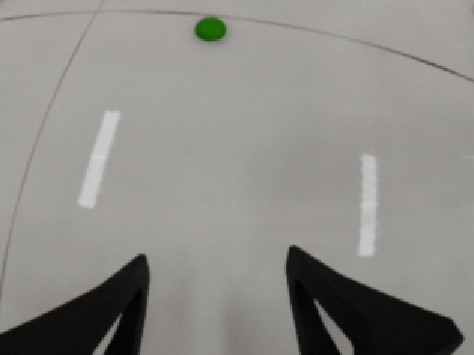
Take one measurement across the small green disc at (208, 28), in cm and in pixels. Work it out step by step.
Actual size ~ 2.9 cm
Edges: (194, 28), (225, 28)
Size in pixels = 225 - 194 = 31 px
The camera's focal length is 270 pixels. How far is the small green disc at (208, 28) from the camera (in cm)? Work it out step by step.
Depth = focal length * actual size / size in pixels = 270 * 2.9 / 31 = 25.3 cm
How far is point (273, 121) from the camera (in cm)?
21.1
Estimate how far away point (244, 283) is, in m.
0.167
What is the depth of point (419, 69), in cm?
22.9
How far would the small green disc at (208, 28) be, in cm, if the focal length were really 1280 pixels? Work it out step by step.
Depth = focal length * actual size / size in pixels = 1280 * 2.9 / 31 = 119.7 cm
